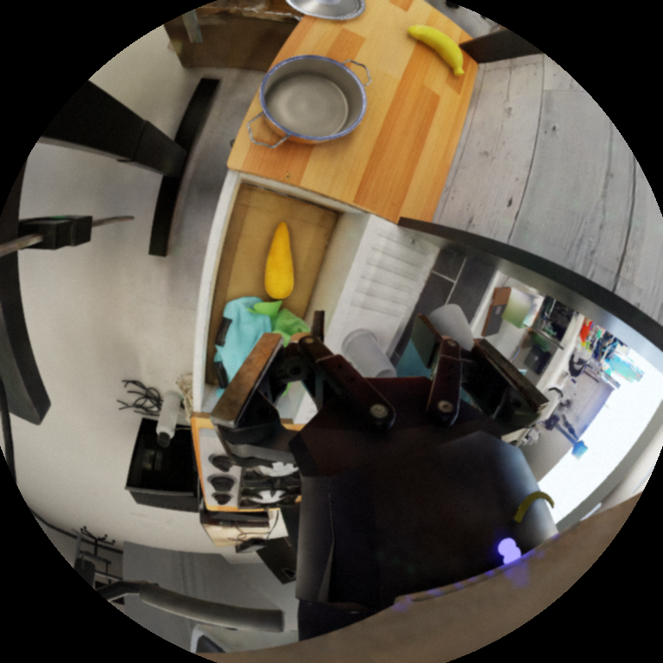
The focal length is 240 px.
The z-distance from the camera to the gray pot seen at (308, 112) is 16.9 cm.
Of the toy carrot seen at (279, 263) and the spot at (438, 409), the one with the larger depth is the toy carrot seen at (279, 263).
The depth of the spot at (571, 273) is 9.6 cm.
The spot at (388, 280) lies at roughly 29.4 cm from the camera.
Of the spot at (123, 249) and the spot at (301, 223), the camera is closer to the spot at (301, 223).
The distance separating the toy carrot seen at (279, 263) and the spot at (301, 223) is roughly 7.0 cm.
